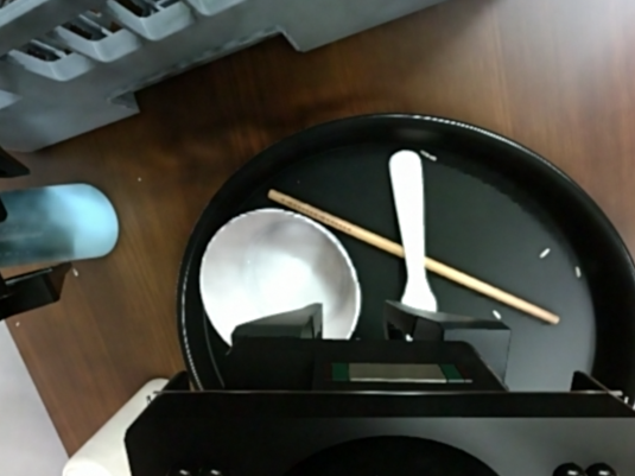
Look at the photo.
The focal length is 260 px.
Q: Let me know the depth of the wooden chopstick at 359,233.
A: approximately 19.8cm
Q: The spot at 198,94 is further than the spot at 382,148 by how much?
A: approximately 3.8cm
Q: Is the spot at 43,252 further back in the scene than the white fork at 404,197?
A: yes
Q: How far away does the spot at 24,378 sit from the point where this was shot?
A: approximately 35.9cm
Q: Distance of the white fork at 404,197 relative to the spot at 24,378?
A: approximately 51.6cm
